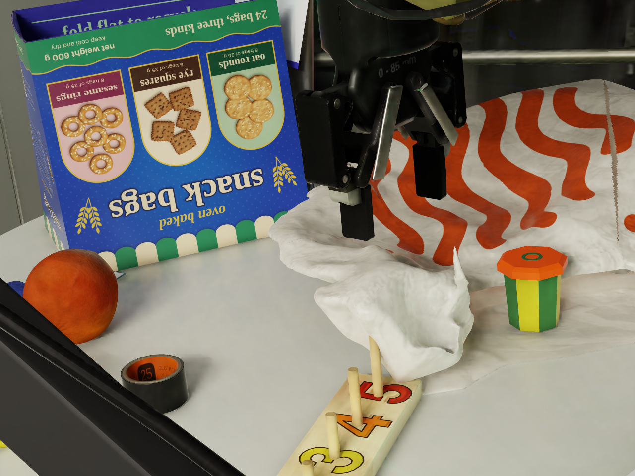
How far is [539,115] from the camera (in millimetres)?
1129

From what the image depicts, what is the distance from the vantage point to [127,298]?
1046mm

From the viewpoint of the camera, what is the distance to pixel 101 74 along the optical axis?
1046mm

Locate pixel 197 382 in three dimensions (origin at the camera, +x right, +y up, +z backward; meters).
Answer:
(-0.090, -0.108, -0.882)

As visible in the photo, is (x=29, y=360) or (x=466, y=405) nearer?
(x=29, y=360)

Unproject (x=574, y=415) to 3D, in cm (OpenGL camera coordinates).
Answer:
(17.1, -11.8, -78.4)

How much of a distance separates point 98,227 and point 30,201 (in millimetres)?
604

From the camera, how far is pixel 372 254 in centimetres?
84.9

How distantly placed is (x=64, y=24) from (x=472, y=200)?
1.473ft

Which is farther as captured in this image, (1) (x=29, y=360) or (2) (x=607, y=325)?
(2) (x=607, y=325)

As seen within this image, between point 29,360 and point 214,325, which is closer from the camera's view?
point 29,360

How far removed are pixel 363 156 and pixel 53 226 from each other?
0.523m

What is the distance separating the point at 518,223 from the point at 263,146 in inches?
10.47

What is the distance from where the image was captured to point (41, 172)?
115.6cm

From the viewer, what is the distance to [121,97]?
1.060 meters

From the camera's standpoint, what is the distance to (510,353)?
0.873 meters

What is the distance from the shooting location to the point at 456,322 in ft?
2.678
